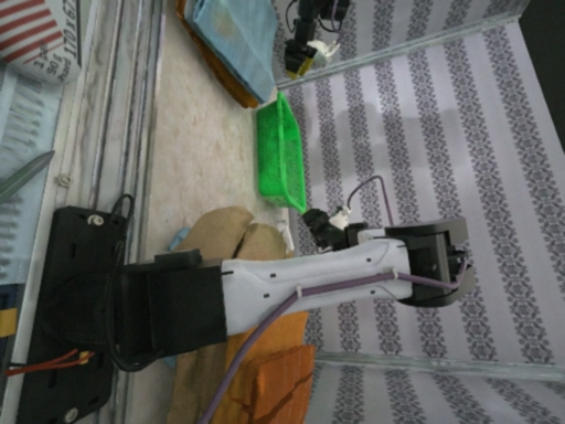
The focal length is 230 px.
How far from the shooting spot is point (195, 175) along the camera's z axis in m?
0.442

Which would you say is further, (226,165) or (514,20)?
(514,20)

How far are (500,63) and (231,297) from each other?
49.99 inches

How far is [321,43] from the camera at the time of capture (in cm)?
65.6

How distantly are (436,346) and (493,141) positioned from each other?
2.448 ft

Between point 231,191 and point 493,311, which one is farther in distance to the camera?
point 493,311

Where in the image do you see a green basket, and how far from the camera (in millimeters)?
(273, 187), 692 millimeters

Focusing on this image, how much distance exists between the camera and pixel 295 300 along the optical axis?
0.214 meters

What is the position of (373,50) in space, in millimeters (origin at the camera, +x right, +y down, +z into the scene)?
(397, -705, 1014)

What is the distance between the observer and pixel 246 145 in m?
0.682

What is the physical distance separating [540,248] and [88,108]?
3.837ft

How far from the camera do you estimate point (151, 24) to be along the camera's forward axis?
1.347 ft

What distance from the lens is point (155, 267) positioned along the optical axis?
0.668 feet

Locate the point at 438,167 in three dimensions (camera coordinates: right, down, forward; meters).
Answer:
(0.595, -0.170, 0.886)

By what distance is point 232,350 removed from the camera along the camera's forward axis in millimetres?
310

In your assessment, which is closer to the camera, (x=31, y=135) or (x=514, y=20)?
(x=31, y=135)

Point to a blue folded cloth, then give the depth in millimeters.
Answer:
(235, 27), 465 millimeters

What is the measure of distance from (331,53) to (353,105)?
43.0 centimetres

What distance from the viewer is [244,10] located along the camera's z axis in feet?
1.702
